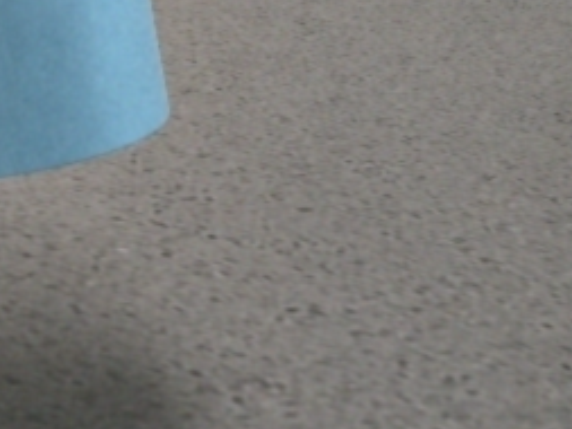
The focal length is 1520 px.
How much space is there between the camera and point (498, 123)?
1.559 feet

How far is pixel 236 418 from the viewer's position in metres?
0.28

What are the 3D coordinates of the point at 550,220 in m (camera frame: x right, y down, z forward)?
(0.069, 0.002, 0.402)

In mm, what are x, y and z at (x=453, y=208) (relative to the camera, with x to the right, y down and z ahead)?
(44, -1, 401)

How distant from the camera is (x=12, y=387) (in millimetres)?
283

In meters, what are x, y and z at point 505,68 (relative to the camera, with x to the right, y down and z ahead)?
(0.076, -0.050, 0.534)

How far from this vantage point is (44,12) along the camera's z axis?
20.4 centimetres

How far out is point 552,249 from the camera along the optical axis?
38.3cm

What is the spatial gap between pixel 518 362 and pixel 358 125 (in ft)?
0.49

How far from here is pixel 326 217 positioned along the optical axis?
1.258ft

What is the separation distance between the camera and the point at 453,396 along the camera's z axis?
0.30 metres

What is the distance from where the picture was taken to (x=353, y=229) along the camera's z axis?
0.38m

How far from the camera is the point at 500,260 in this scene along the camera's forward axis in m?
0.37
